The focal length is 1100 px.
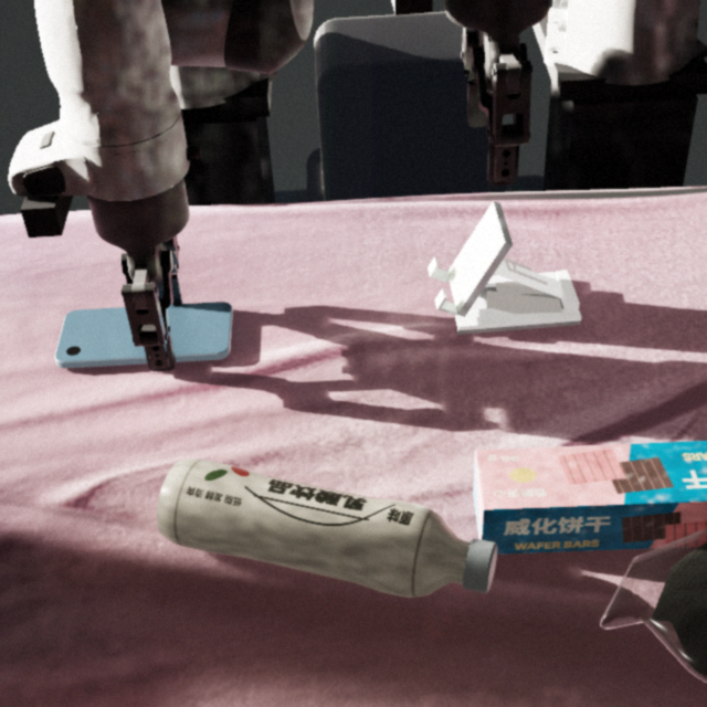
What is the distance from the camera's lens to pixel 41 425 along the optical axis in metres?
0.88

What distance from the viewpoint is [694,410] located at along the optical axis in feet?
2.81

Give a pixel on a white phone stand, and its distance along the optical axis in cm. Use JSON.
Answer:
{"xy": [518, 309], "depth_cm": 94.5}

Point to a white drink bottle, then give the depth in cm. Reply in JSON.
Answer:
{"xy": [245, 528], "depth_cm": 72.3}

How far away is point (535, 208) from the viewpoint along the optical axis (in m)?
1.08

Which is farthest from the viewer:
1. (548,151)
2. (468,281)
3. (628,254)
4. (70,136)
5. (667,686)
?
(548,151)

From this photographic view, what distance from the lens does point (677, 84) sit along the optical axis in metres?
1.24

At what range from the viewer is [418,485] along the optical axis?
0.81m

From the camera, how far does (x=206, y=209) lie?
1.11 m

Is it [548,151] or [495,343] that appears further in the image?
[548,151]

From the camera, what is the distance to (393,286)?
0.99 metres

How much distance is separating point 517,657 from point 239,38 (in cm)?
47.2

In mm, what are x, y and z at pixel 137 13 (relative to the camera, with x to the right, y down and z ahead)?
(-144, -226, 733)

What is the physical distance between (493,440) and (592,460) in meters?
0.10

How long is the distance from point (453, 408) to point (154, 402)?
9.49 inches

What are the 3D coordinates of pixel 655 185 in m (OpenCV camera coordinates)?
(0.361, -0.201, 1.314)

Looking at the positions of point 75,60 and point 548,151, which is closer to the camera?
point 75,60

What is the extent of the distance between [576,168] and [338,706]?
2.651 feet

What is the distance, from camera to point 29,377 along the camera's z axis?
3.021 feet
